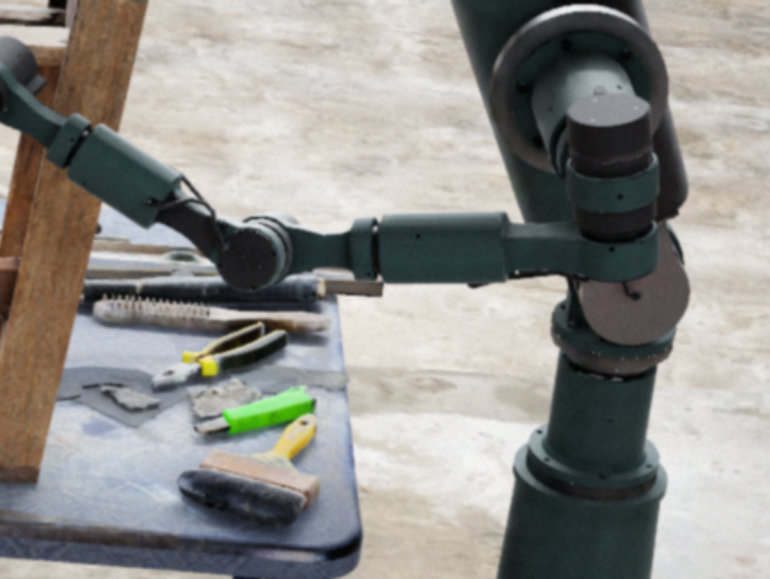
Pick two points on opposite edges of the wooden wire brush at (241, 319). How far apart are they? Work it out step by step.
Actual span ≈ 25.6 cm
Edge pixels: (93, 306), (329, 328)
Apparent span = √((329 - 93)² + (328 - 306)²) = 237 px
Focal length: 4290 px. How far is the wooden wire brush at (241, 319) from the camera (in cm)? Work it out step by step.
Distance = focal length · actual span / apparent span = 4290 · 25.6 / 237 = 463.4 cm
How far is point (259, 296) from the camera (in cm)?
466.2
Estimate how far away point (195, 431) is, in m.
4.40
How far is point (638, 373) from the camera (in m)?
4.33
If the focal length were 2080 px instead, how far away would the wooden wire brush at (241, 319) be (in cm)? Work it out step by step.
Distance = focal length · actual span / apparent span = 2080 · 25.6 / 237 = 224.7 cm
